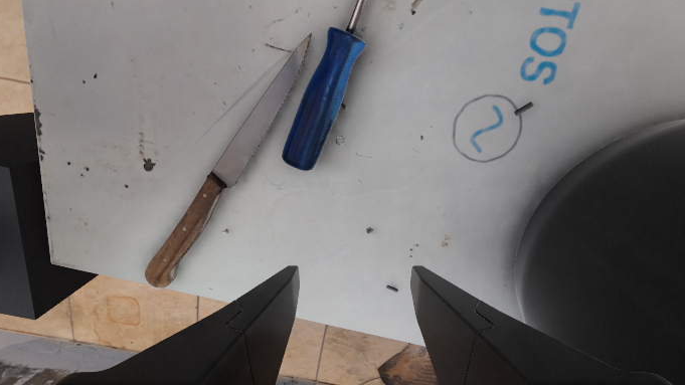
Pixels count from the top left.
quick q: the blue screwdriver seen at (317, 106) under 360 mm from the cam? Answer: Yes.
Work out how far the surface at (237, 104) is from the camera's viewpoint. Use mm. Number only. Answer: 222
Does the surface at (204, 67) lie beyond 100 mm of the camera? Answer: Yes.
